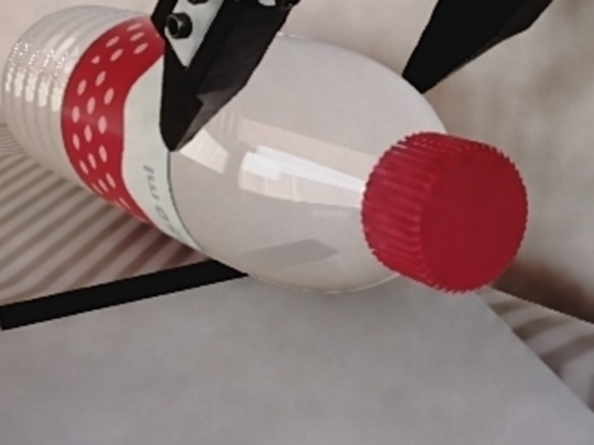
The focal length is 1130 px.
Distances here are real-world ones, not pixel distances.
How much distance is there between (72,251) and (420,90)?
0.389 feet

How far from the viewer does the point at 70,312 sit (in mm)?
288

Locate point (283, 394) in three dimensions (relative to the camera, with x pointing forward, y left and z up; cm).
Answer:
(23.7, 0.3, -3.6)

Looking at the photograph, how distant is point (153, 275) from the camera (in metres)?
0.305

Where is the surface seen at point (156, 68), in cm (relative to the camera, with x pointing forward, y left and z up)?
(30.0, 3.8, 4.1)

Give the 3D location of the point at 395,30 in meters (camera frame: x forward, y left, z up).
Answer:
(0.341, -0.030, 0.059)

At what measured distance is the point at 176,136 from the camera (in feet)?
0.799

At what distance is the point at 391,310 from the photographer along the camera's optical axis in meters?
0.270

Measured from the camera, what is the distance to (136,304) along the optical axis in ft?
0.951

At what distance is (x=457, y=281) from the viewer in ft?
0.766

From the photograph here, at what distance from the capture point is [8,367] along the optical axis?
263mm

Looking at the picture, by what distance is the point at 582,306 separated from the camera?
1.062 feet

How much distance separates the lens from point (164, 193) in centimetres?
28.7
